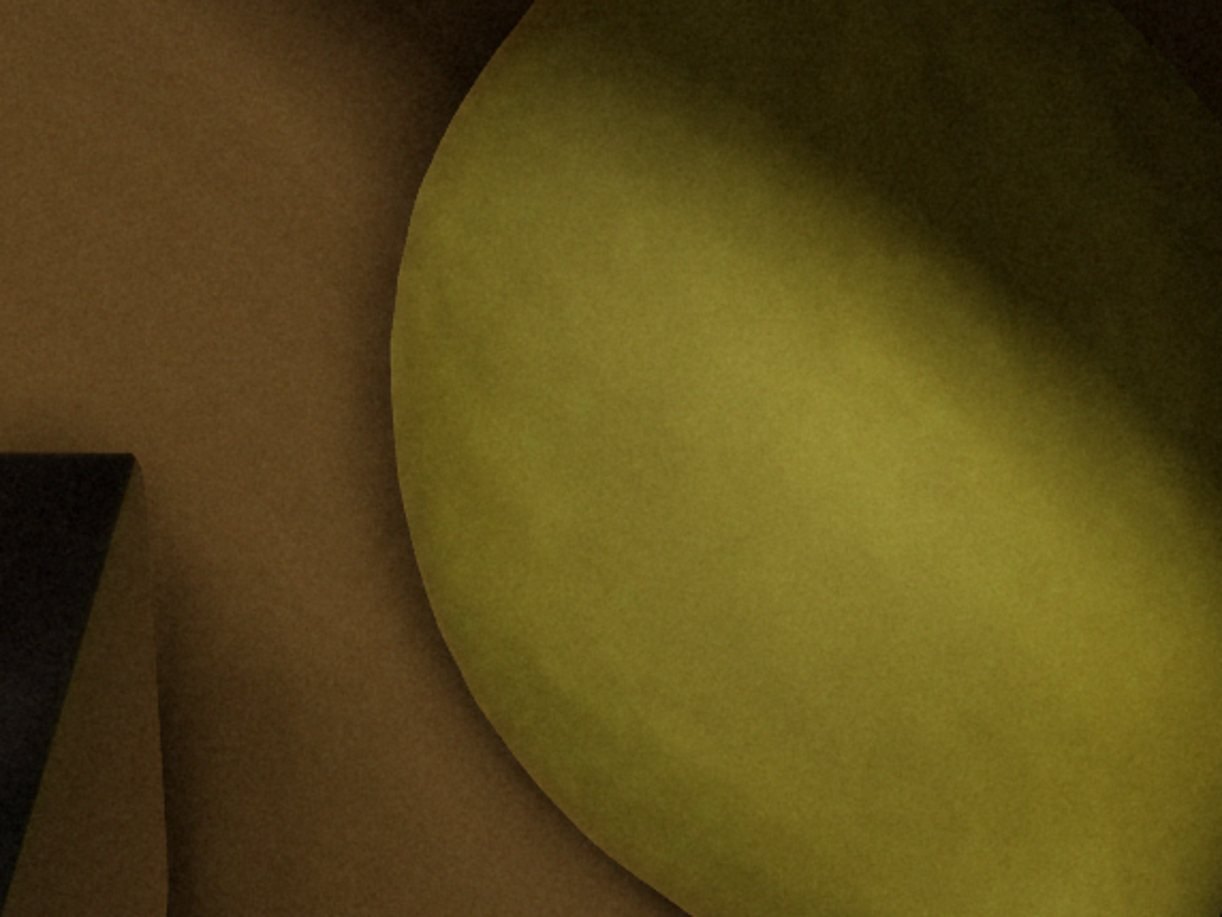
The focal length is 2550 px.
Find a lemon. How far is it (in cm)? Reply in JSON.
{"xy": [983, 603], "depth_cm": 9.1}
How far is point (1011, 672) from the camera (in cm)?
9.2
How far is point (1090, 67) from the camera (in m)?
0.101
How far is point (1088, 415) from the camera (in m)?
0.092
